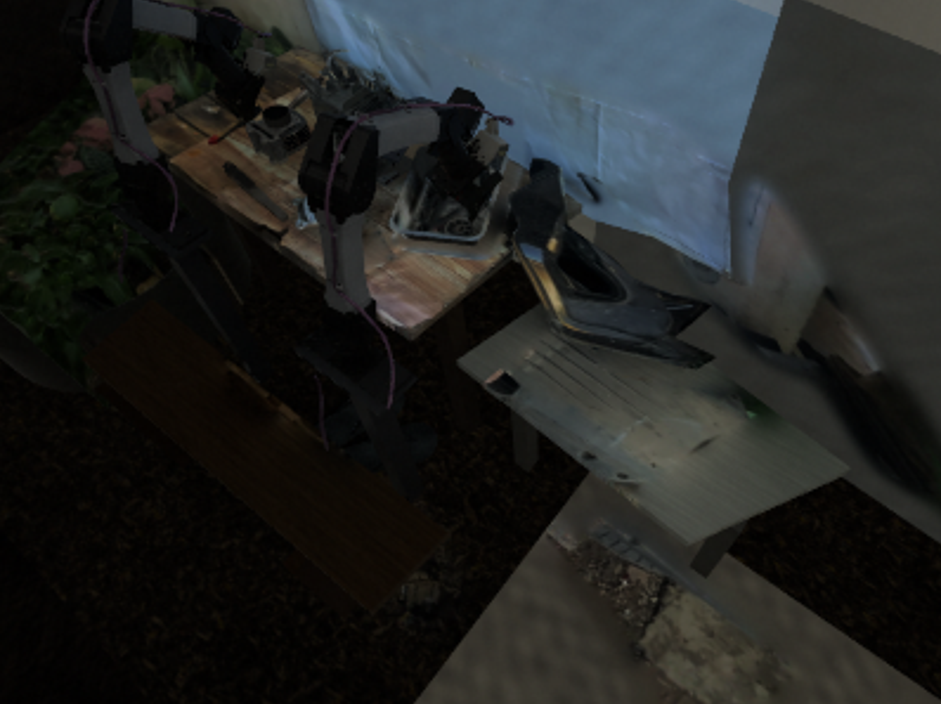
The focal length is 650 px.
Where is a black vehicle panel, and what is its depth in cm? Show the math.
Position in the image: (587, 291)
Endpoints: (511, 206), (686, 368)
Apparent size = sqrt((686 - 511)^2 + (368 - 206)^2) = 238 px
True size: about 51.4 cm
Distance = focal length * true size / apparent size = 650 * 51.4 / 238 = 140.4 cm
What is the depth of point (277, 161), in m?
1.523
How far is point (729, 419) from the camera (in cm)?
133.0
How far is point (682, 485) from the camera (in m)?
1.250
